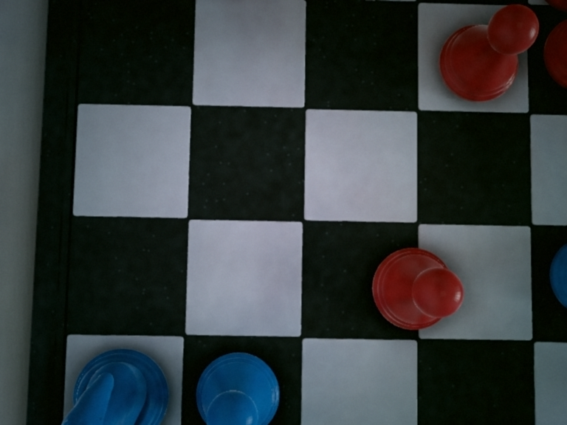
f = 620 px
**Question:** Let me know the depth of the point at (487, 314). Reply in plain English.
**Answer:** Roughly 11.6 cm from the viewpoint.

**Question:** What's the range from the camera to the red pawn located at (420, 282)? Reply in plain English.
**Answer:** Roughly 9.6 cm from the viewpoint.

**Question:** Am I right that the blue pawn located at (237, 394) is closer to the camera than the point at (498, 110), or not? Write 1 for yes and 0 for no.
**Answer:** 1

**Question:** How much farther into the scene does the point at (33, 30) lie than the point at (225, 262)? Reply in plain English.
**Answer:** 2.0 cm more distance.

**Question:** Let me know the depth of the point at (272, 335). Reply in plain English.
**Answer:** I'd say 11.5 cm.

**Question:** How far does the point at (46, 51) lie from the point of view of this shot? Reply in plain English.
**Answer:** Approximately 12.0 cm.

**Question:** distance camera the point at (115, 234)
Reply in plain English.
**Answer:** It's 11.6 cm away.

**Question:** The blue pawn located at (237, 394) and the red pawn located at (420, 282): distance? Reply in plain English.
**Answer:** Estimated: 3.3 cm.

